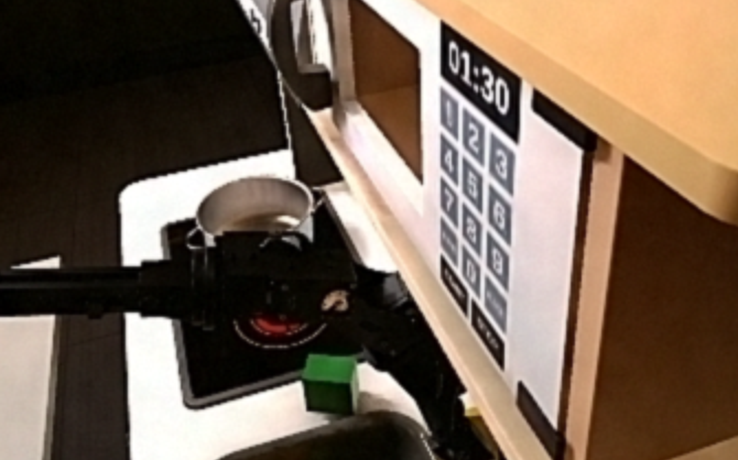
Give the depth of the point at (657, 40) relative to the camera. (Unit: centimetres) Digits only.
15.5
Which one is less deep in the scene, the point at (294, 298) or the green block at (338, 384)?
point at (294, 298)
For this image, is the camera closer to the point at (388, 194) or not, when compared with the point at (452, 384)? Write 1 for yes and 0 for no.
1
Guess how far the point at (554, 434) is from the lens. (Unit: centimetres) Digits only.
22.5
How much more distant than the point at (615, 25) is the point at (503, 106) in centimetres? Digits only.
3.7
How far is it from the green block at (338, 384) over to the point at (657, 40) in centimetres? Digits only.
44.9
